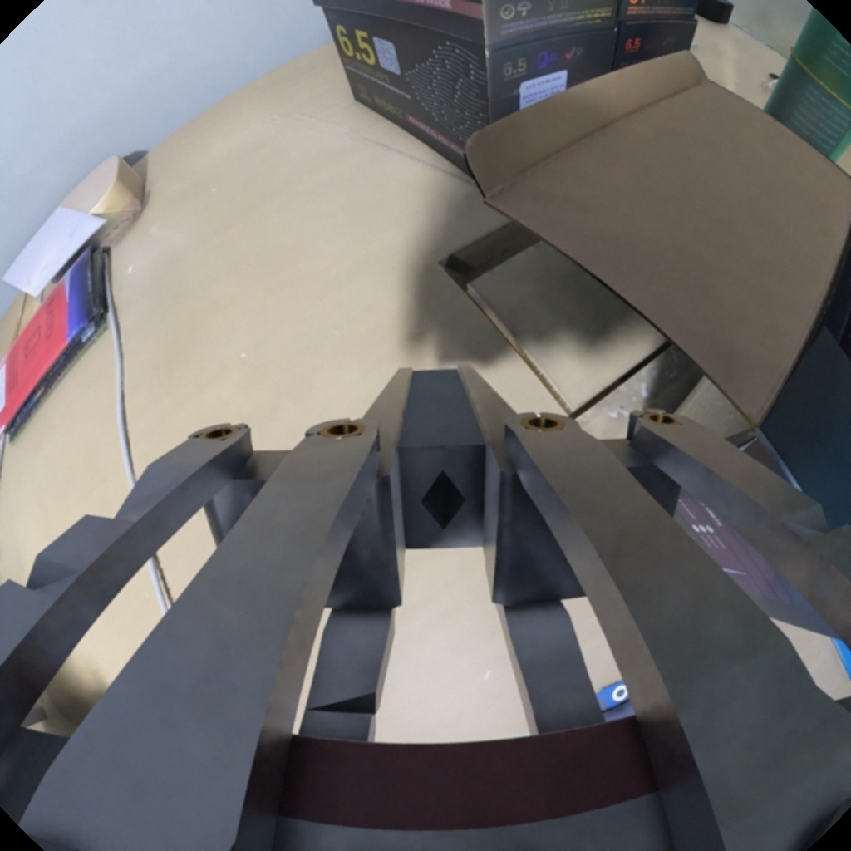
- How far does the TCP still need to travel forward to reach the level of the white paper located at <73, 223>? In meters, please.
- About 0.142 m.
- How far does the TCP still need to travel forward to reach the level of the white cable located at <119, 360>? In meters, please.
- About 0.101 m.
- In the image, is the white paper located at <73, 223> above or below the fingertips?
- Above.
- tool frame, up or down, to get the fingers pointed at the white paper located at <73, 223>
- Up.
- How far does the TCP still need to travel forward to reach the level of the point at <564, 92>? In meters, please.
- About 0.010 m.
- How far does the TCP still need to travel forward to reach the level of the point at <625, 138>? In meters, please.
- About 0.013 m.
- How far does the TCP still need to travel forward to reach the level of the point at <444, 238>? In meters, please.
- About 0.107 m.
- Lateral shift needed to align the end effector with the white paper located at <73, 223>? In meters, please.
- Left 0.310 m.
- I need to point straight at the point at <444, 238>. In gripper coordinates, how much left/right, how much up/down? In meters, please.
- Right 0.006 m, then up 0.064 m.
